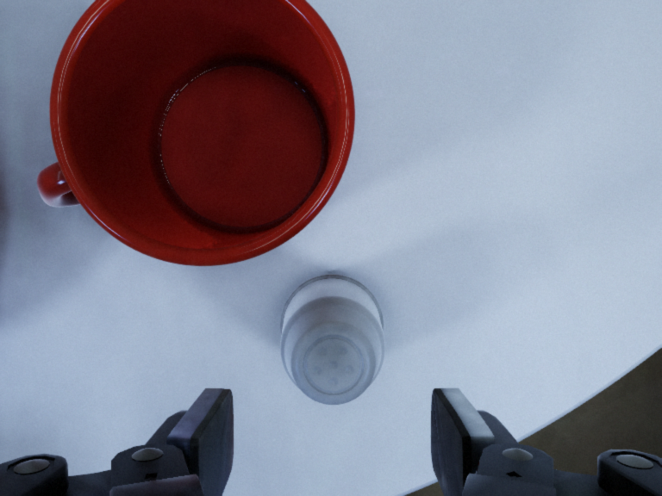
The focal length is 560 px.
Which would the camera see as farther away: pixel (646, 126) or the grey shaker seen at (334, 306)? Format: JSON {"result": "pixel (646, 126)"}
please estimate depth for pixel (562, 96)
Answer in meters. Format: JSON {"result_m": 0.250}
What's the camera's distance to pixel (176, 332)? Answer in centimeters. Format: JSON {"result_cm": 25.5}
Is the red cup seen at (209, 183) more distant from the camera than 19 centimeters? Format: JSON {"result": true}
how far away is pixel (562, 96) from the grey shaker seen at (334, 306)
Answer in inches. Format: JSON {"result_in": 5.7}
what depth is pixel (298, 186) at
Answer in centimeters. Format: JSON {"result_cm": 24.8}
